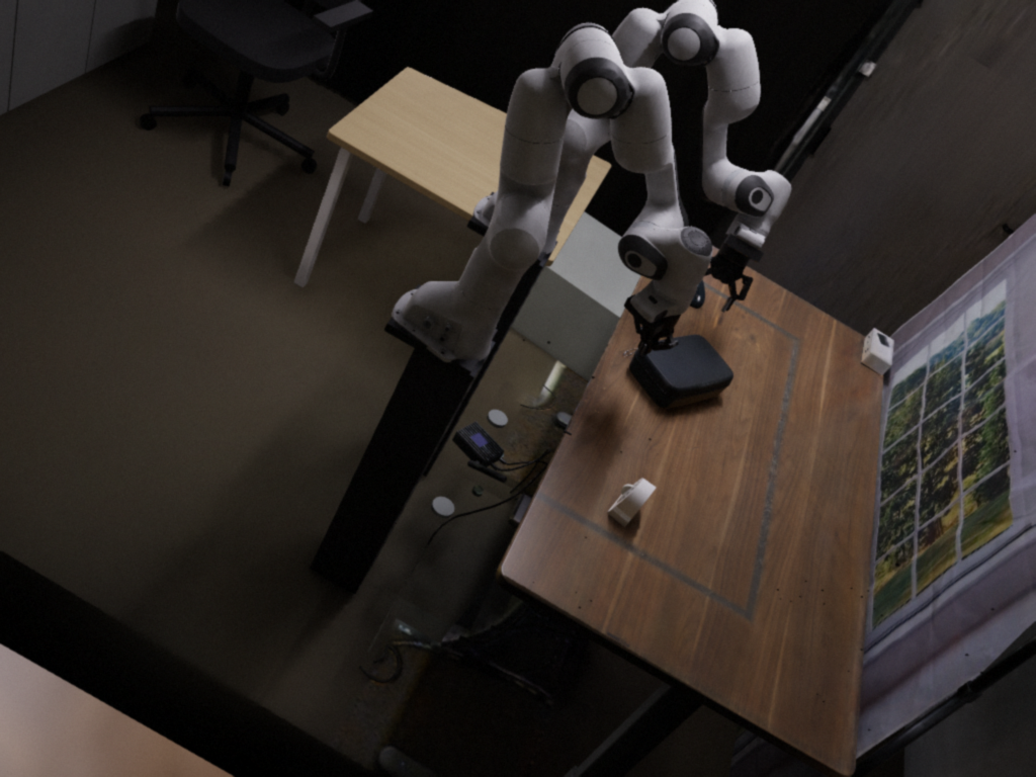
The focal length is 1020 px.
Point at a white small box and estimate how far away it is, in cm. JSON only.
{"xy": [879, 353], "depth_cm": 282.4}
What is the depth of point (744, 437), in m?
2.38
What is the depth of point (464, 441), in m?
2.75
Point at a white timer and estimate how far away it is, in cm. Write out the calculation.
Pixel: (623, 506)
Edge pixels: (614, 518), (645, 480)
Size in pixels = √((645 − 614)² + (518 − 480)²) = 49 px
True size ≈ 9.9 cm
Depth = focal length × true size ÷ size in pixels = 1020 × 9.9 ÷ 49 = 206.1 cm
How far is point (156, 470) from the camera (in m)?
2.71
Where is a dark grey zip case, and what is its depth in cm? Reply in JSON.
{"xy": [689, 367], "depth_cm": 235.3}
